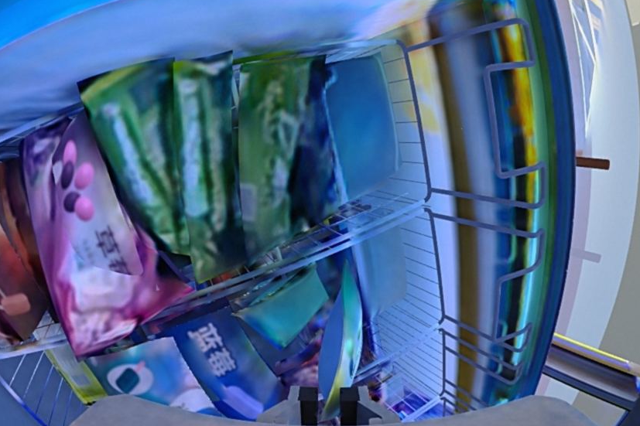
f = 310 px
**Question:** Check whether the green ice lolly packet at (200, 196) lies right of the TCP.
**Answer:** no

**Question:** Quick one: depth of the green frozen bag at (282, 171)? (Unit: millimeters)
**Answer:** 254 millimetres or so.

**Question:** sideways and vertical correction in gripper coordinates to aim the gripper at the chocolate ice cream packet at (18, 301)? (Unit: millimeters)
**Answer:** To center the chocolate ice cream packet at (18, 301) on the tool axis, the gripper moves 277 millimetres to the left and 12 millimetres up.

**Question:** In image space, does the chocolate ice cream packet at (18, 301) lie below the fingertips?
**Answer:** No.

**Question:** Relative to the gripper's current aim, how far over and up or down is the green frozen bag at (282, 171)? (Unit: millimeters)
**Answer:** Correction is 39 millimetres to the left and 137 millimetres up.

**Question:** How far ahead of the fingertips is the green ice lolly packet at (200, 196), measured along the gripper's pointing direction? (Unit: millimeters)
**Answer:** Close to 72 millimetres.

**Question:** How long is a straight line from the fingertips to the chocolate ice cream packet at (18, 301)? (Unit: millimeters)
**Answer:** It's 278 millimetres.

